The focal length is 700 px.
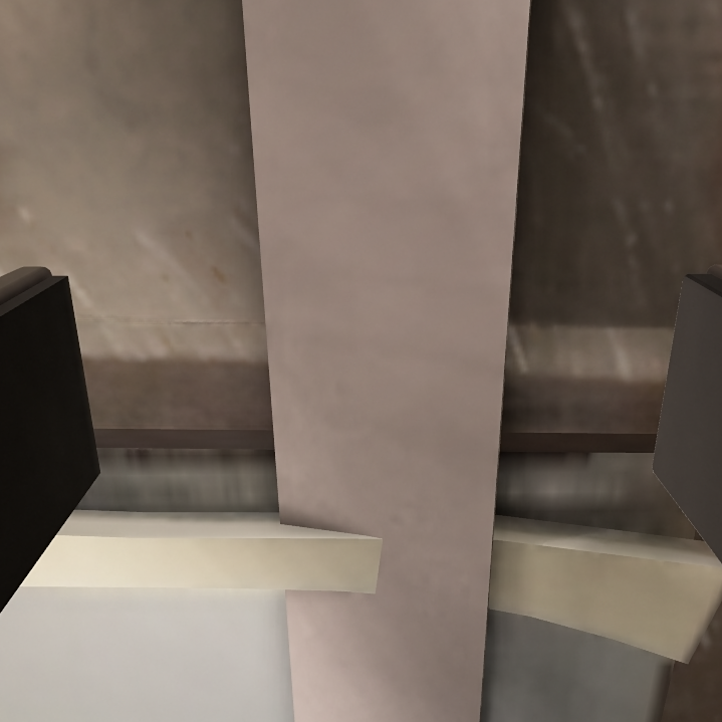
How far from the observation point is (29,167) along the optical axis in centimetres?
15.3

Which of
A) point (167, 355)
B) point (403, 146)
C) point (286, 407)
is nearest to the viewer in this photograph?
point (403, 146)

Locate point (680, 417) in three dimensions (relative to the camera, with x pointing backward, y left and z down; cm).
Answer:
(-8.7, -4.0, 0.7)

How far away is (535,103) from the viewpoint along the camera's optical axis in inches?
5.75

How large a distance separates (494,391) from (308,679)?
9.2cm

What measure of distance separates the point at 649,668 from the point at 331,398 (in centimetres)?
11.3

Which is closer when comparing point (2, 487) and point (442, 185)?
point (2, 487)

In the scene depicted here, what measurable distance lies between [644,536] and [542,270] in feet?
0.212

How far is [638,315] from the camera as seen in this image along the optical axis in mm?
162

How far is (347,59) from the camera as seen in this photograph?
116mm

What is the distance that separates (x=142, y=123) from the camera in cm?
14.9

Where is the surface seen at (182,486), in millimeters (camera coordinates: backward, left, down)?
(-160, 41, 29)

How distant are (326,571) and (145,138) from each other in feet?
0.335

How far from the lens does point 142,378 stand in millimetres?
170

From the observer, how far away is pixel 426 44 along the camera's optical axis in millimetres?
112

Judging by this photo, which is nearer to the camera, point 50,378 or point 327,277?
point 50,378

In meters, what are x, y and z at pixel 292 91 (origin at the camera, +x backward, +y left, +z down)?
(-0.120, 0.012, -0.046)

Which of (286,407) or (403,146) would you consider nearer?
(403,146)

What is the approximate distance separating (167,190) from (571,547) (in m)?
0.118

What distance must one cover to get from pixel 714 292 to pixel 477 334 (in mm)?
53

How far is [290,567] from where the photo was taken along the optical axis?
0.507 ft

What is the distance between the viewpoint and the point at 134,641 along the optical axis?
0.581 feet

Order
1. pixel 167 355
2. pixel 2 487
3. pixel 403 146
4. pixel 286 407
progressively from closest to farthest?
1. pixel 2 487
2. pixel 403 146
3. pixel 286 407
4. pixel 167 355
